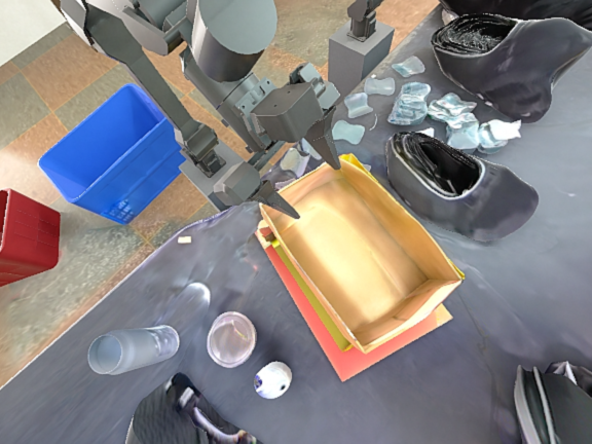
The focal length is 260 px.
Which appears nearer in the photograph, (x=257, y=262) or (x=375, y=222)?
(x=375, y=222)

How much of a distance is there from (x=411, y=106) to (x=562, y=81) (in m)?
0.385

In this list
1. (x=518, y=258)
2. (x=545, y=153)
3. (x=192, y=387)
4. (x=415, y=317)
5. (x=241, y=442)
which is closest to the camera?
(x=415, y=317)

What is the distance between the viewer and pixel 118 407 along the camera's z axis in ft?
1.635

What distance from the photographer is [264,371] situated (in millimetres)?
423

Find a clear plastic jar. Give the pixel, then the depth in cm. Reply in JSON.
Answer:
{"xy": [107, 348], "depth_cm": 42.7}

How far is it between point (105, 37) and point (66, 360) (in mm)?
642

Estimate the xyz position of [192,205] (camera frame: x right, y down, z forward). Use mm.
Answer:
(-612, -100, 1511)

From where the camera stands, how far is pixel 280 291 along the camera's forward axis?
556mm

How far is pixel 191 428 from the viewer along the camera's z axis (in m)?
0.440

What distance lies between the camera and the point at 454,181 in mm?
586

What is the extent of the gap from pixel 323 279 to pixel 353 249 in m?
0.081

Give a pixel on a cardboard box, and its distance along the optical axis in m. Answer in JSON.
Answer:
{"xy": [392, 289], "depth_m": 0.494}

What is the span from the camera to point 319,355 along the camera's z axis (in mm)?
506

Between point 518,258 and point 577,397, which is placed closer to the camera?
point 577,397

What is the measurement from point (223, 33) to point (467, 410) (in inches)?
24.40

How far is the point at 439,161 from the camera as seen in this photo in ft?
1.899

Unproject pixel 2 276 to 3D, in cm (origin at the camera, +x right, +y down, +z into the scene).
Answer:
(-164.7, 30.9, 135.2)

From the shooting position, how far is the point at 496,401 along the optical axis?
1.515 ft
